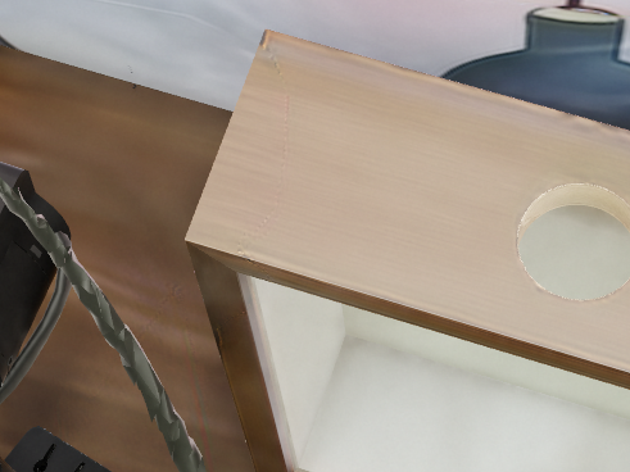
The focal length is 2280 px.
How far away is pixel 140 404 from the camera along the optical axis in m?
0.94

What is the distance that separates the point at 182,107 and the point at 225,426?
0.15 meters

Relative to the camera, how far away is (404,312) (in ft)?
2.19

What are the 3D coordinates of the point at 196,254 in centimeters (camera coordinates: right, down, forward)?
(-3.5, 0.6, 68.4)

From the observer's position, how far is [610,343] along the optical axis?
656 millimetres

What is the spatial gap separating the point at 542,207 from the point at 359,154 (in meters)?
0.06

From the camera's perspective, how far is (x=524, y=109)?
68.4 cm

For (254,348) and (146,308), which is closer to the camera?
(254,348)

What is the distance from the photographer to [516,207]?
26.50 inches

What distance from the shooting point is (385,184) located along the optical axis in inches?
26.70

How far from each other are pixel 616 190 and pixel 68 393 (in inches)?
13.50

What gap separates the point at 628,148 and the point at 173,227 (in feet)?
1.09

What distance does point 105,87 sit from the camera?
997mm

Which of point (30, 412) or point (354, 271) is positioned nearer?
point (354, 271)

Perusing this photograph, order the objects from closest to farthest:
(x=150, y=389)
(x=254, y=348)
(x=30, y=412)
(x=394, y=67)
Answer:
1. (x=150, y=389)
2. (x=394, y=67)
3. (x=254, y=348)
4. (x=30, y=412)

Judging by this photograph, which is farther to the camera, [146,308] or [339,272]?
[146,308]

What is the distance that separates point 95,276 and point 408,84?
1.009 ft

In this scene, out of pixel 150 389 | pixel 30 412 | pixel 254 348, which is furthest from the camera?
pixel 30 412

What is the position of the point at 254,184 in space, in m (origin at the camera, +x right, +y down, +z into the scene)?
(-0.018, -0.015, 0.681)

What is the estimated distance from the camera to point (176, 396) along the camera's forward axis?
944mm

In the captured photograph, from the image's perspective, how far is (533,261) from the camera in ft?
2.58

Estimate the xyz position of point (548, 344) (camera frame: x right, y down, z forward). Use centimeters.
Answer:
(6.7, 3.1, 65.7)

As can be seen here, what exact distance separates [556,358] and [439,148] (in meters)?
0.07
